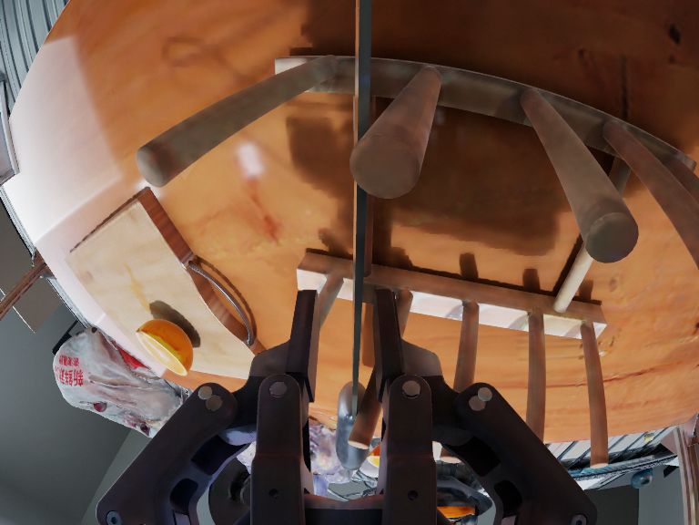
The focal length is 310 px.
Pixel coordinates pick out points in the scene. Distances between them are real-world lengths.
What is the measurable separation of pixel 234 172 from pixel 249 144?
0.081ft

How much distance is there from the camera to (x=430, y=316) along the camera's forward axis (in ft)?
0.70

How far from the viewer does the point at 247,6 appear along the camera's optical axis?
11.2 cm

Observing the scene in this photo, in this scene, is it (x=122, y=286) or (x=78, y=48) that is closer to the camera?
(x=78, y=48)

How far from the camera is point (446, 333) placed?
219 mm

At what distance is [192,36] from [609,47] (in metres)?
0.21

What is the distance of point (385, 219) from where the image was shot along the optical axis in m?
0.17

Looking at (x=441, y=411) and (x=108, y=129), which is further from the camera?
(x=108, y=129)

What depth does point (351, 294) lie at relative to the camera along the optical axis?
0.630ft

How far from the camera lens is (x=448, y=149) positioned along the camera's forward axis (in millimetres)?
138

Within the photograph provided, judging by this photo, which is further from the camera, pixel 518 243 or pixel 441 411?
pixel 518 243

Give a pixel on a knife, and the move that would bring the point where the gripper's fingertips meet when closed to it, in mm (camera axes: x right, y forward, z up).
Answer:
(347, 409), offset (0, 12, -52)

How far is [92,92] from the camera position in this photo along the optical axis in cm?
16.2

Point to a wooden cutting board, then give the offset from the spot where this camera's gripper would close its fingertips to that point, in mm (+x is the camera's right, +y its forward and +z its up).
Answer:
(134, 261), offset (-215, 136, 18)

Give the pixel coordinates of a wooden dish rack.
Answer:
(390, 153)

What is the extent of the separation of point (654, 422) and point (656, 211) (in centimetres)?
37.0

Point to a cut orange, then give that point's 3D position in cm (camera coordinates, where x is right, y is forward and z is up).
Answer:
[161,330], at (-19.3, 27.0, -7.0)

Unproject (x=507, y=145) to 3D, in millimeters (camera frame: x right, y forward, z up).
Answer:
(76, 127, 56)

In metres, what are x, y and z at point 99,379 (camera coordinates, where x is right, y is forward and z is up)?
(-0.561, 0.496, -0.263)

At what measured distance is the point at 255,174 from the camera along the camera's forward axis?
17.8 cm

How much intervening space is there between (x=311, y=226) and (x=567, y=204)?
0.15 m
